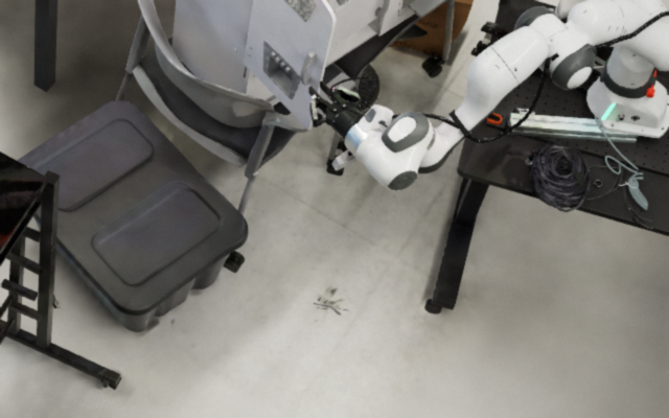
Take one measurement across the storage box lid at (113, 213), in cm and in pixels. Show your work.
Real size ≈ 43.7 cm
Edges: (62, 250), (188, 160)
Size in the image = √((188 − 62)² + (250 − 160)²) = 155 px
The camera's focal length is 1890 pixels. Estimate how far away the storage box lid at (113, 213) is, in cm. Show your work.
Distance from the camera = focal length × real size / size in the image = 1890 × 43.7 / 155 = 532.9 cm
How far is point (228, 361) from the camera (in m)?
5.232
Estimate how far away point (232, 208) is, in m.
5.148
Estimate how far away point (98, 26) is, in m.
5.750
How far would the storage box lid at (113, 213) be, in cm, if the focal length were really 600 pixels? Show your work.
Distance from the camera = focal length × real size / size in the image = 600 × 43.7 / 155 = 169.2 cm
